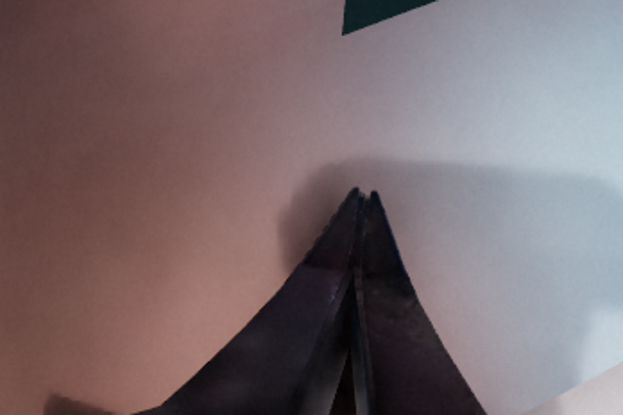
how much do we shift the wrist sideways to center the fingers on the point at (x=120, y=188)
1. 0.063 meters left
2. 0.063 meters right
1

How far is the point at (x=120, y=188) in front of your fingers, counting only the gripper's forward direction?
0.009 meters

